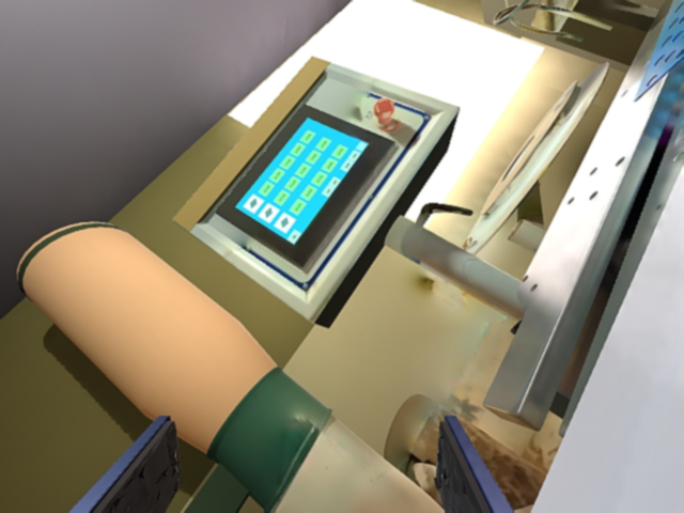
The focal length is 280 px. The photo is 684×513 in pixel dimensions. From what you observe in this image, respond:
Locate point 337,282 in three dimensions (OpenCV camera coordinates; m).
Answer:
(-0.007, 0.039, 0.413)

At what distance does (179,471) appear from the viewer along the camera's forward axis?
9.5cm

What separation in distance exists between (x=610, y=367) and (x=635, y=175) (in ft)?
0.714

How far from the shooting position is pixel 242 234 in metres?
0.475

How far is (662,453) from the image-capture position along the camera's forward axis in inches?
4.82

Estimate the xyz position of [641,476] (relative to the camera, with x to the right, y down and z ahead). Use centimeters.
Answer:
(13.5, 9.9, 12.4)

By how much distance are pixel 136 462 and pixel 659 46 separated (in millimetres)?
507

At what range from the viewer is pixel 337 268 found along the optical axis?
0.420 meters

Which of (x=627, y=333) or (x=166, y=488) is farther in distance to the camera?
(x=627, y=333)

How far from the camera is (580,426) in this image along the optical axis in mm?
166

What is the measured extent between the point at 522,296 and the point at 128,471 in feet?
1.185

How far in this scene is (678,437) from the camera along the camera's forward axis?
0.121 metres

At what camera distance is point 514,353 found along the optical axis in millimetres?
260

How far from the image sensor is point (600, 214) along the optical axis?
10.53 inches

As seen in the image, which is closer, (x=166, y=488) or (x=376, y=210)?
(x=166, y=488)

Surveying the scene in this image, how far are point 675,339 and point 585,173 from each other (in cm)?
30.5

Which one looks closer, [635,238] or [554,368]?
[554,368]
